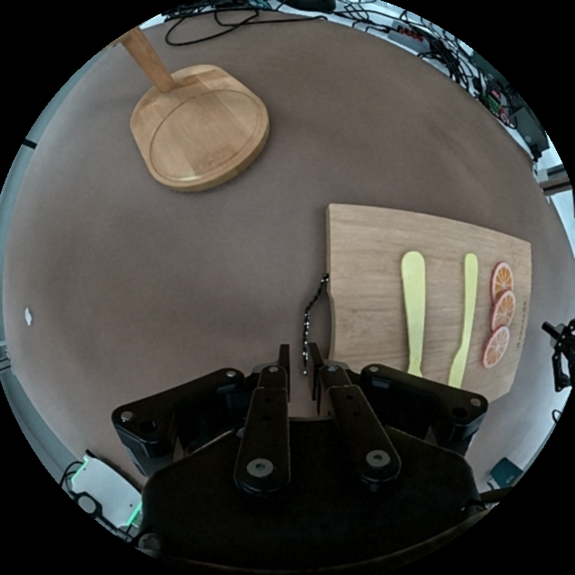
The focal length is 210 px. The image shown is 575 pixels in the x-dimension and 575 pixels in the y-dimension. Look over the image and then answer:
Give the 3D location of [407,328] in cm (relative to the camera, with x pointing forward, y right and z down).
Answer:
(15.8, 10.4, 3.5)

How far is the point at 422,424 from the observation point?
0.201 ft

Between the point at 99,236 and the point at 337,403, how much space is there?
0.28m

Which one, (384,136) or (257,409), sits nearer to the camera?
(257,409)

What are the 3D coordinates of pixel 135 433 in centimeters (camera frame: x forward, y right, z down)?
(3.7, -4.3, 4.1)

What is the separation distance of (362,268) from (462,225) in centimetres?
12.5

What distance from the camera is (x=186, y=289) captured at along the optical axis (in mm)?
175

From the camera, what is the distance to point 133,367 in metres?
0.18

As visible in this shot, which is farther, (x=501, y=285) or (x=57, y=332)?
(x=57, y=332)

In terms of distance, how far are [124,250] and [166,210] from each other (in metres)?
0.07

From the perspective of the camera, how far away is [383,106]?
0.16m

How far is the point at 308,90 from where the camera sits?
15.7cm

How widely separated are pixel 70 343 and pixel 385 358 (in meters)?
0.42

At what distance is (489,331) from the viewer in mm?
158

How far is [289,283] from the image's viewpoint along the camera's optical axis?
17.4cm

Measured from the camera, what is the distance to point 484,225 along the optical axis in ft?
0.54
